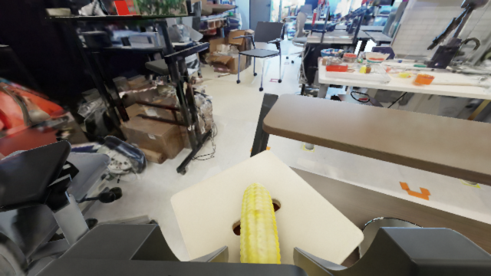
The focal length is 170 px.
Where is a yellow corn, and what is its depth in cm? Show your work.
Location: (260, 221)
Edge pixels: (240, 223), (275, 223)
Size in pixels = 275 - 240 = 35 px
True size: about 3.1 cm
Depth = focal length * true size / size in pixels = 170 * 3.1 / 35 = 15.1 cm
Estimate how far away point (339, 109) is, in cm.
32.8
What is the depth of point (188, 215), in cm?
18.3
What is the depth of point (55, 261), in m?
0.039
